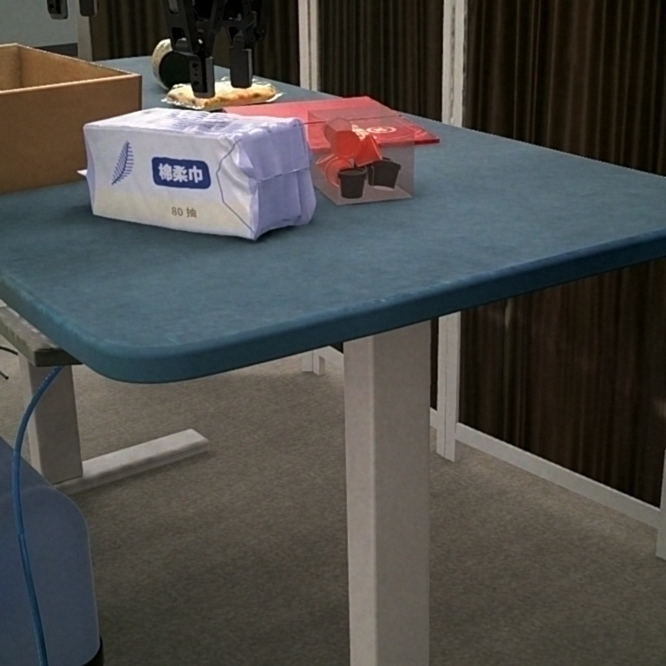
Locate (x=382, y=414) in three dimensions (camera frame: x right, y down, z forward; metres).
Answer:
(0.051, 0.084, 1.251)

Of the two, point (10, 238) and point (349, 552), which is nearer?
point (10, 238)

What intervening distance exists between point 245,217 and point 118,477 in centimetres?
124.1

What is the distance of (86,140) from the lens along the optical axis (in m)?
1.22

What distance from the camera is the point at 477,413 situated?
7.356ft

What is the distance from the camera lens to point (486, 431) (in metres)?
2.23

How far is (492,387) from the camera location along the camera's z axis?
2.19 meters

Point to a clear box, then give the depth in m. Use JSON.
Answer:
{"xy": [376, 148], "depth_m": 1.245}

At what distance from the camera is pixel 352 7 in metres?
2.32

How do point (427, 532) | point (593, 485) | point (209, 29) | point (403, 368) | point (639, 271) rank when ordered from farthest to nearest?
point (593, 485)
point (639, 271)
point (427, 532)
point (403, 368)
point (209, 29)

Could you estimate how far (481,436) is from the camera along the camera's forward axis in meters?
2.24

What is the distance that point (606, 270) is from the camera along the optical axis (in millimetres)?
1113

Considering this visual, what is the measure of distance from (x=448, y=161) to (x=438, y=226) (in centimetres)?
27.4

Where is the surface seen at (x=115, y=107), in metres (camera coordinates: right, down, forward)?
(-0.246, -0.255, 1.373)

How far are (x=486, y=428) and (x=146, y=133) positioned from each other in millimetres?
1215

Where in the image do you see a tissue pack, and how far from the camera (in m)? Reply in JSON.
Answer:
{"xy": [272, 166], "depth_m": 1.138}

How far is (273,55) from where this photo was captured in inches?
98.33

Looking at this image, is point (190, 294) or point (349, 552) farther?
point (349, 552)

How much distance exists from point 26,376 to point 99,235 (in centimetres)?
102.2
